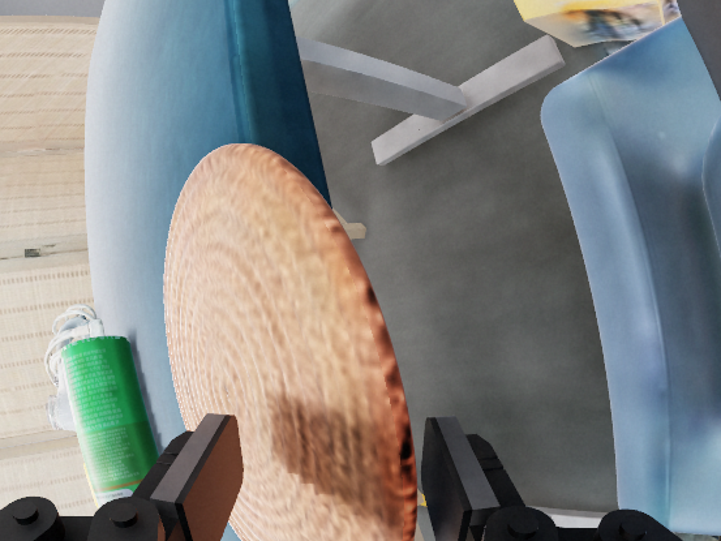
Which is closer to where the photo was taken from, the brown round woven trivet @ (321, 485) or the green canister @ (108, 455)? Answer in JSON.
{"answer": "brown round woven trivet"}
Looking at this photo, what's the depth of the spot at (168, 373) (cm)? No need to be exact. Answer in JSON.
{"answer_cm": 22}
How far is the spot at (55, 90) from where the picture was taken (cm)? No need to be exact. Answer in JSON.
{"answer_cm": 94}
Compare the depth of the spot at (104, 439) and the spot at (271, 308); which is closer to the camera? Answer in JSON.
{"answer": "spot at (271, 308)"}
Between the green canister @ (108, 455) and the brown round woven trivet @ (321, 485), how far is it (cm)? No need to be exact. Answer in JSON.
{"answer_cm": 26}
